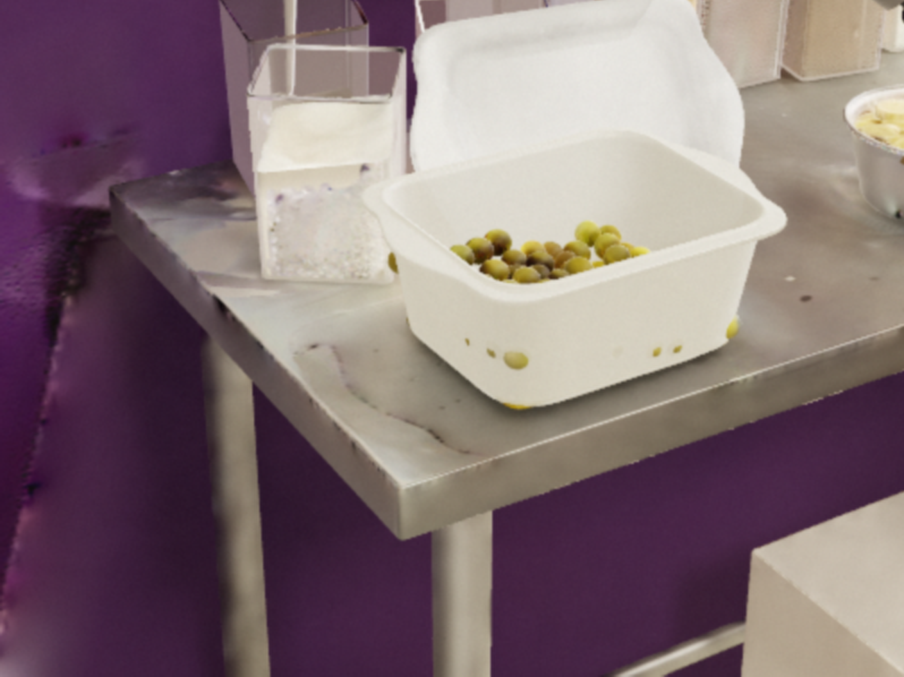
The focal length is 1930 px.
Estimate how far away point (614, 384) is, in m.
1.200
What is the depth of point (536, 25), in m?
1.337
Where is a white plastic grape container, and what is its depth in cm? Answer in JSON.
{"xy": [706, 248], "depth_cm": 115.5}
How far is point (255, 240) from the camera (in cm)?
136.1
